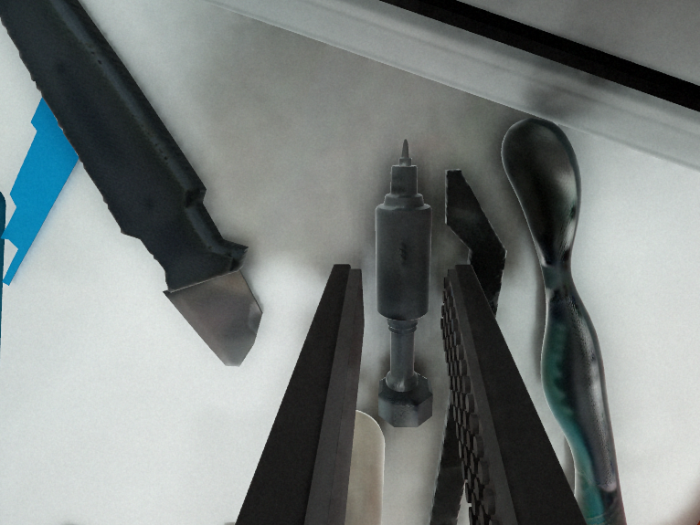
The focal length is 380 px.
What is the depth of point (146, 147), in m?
0.10
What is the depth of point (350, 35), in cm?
7.7
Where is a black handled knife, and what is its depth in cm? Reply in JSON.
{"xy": [123, 171], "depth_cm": 10.3}
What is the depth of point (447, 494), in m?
0.14
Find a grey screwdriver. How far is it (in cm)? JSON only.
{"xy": [409, 243], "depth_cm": 9.8}
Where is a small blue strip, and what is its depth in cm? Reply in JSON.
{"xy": [47, 165], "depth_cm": 10.7}
